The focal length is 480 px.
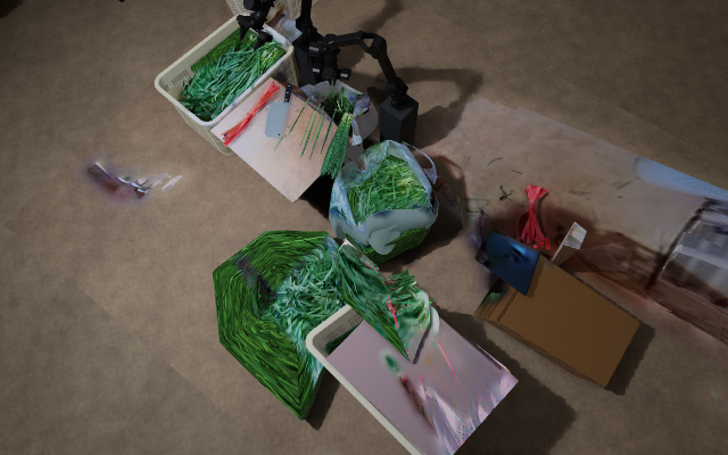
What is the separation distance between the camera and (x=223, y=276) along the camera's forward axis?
7.736ft

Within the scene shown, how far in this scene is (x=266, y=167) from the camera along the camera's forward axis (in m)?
2.29

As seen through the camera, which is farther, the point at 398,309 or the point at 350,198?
the point at 350,198

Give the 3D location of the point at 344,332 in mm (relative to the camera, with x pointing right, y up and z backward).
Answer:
(-93, -494, -2240)

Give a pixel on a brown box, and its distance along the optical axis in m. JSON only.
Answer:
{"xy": [586, 329], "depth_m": 2.220}

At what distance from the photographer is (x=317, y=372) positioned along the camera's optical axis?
7.050 feet

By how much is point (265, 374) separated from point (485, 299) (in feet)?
3.69

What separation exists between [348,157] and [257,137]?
1.766ft

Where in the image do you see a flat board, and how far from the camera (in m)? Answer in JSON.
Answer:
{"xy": [466, 393], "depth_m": 1.880}

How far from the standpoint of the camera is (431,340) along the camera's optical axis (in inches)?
77.01

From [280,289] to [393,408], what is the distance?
0.81 metres

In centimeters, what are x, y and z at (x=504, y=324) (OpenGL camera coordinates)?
(66.0, -45.7, -224.1)

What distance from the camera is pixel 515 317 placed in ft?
7.38

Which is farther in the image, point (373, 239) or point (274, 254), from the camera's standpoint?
point (274, 254)

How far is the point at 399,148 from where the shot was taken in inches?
92.38

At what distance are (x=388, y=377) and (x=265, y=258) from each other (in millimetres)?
879

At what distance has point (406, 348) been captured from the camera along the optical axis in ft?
6.33

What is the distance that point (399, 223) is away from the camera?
225.7 centimetres
